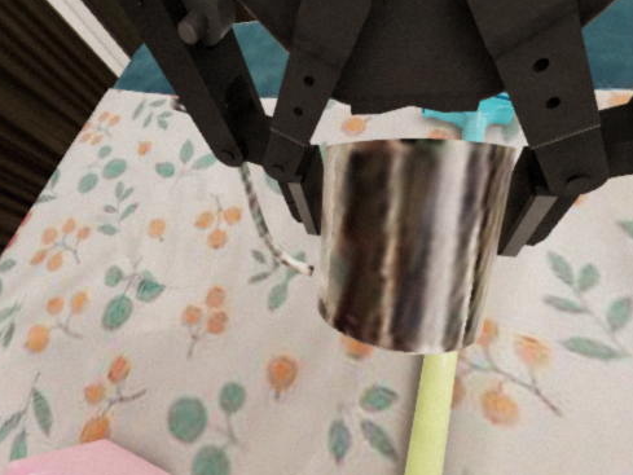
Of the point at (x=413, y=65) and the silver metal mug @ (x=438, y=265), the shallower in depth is the point at (x=413, y=65).
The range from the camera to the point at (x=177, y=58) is 79 millimeters.
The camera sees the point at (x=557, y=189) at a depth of 82 millimeters.
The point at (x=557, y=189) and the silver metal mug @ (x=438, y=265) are 38 millimeters apart.
